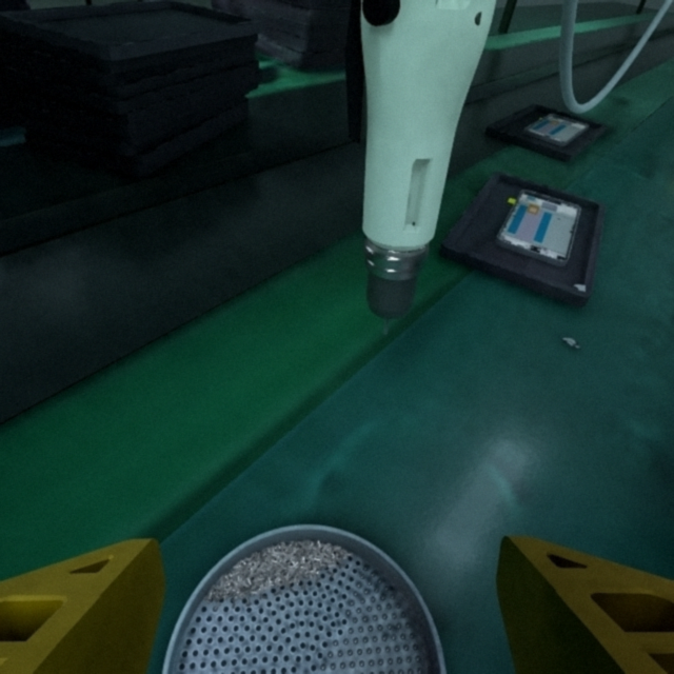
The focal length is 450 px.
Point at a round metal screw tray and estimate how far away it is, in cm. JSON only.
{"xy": [291, 631], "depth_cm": 20.7}
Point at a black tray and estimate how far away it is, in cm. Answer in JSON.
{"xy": [101, 31], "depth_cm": 51.5}
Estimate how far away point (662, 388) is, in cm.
36.6
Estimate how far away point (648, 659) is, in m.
0.050
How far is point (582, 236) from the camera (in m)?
0.538
